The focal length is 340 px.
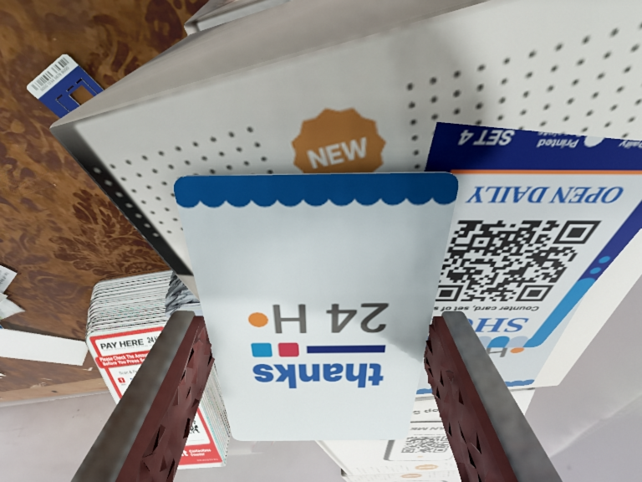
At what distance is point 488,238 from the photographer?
0.08 m

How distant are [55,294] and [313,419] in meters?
0.43

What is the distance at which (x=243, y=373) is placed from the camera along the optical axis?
0.09 m

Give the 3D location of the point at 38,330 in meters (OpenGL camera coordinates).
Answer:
(-0.377, -0.119, -0.453)

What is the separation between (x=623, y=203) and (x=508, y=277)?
0.097 feet

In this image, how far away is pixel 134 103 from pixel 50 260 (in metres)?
0.39

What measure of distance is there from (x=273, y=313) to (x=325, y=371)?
0.079 feet

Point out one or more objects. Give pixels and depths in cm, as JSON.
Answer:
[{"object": "white logo card", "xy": [299, 286], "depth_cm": 7.6}, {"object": "blue chip card", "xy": [54, 74], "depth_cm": 22.1}, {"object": "sign cards", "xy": [160, 308], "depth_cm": 35.7}]

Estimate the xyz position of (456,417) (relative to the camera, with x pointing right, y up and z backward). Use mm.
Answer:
(27, -35, -67)

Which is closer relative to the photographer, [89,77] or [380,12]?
[380,12]

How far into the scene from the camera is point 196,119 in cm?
6.2

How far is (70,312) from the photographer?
424 millimetres

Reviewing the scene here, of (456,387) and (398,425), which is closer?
(456,387)

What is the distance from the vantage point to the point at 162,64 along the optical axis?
0.09m

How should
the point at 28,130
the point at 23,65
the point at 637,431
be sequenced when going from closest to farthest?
the point at 23,65 → the point at 28,130 → the point at 637,431

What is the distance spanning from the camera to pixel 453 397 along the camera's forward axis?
67 millimetres

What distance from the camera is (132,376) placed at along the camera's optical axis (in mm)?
381

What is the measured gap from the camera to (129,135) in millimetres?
65
